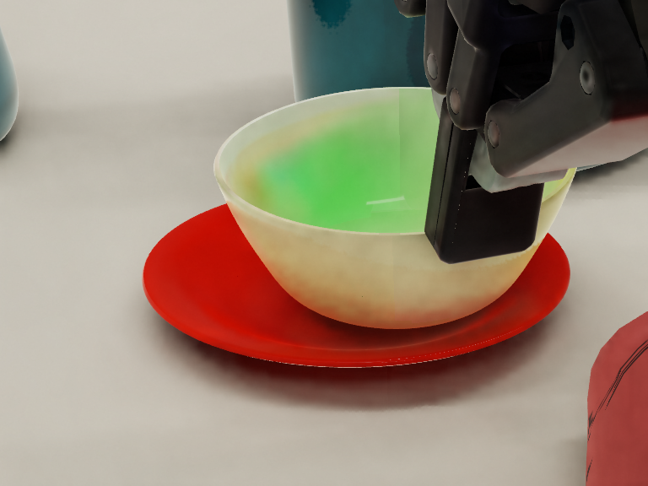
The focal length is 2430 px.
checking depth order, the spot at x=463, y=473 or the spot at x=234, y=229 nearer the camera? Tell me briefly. The spot at x=463, y=473, by the look of it.
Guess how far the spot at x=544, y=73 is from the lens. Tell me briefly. Estimated at 0.472 m.
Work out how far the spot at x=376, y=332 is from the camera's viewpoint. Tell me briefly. About 0.552 m.
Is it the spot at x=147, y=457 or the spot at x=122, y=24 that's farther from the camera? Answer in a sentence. My answer is the spot at x=122, y=24.
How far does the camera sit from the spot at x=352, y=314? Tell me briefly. Roughly 0.538 m.
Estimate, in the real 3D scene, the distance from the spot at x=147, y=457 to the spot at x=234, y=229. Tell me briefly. 0.098 m
